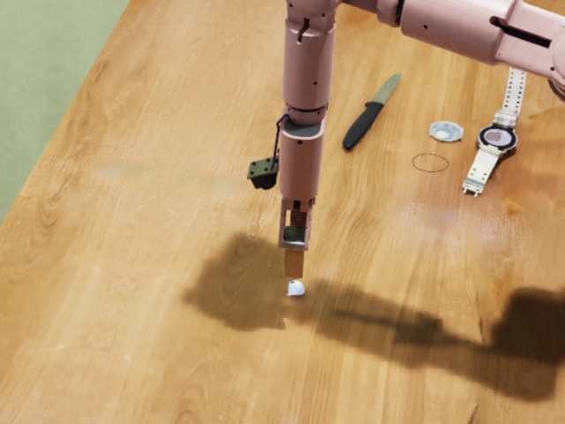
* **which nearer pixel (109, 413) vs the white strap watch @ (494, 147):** Pixel (109, 413)
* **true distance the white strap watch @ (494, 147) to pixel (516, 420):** 1.5 feet
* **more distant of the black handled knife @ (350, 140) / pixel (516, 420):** The black handled knife @ (350, 140)
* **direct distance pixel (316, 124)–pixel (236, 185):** 1.1 feet
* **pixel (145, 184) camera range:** 5.1 feet
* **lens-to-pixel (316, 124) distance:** 4.1 feet
